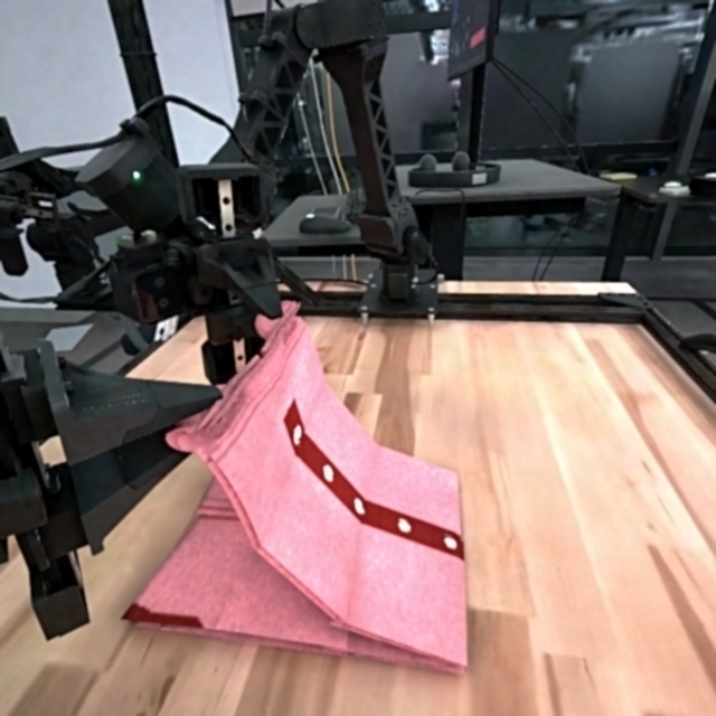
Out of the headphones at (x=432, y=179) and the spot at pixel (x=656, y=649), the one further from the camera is the headphones at (x=432, y=179).
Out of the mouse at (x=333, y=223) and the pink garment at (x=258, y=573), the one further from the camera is the mouse.
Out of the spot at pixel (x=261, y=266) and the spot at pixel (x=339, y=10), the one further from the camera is the spot at pixel (x=339, y=10).
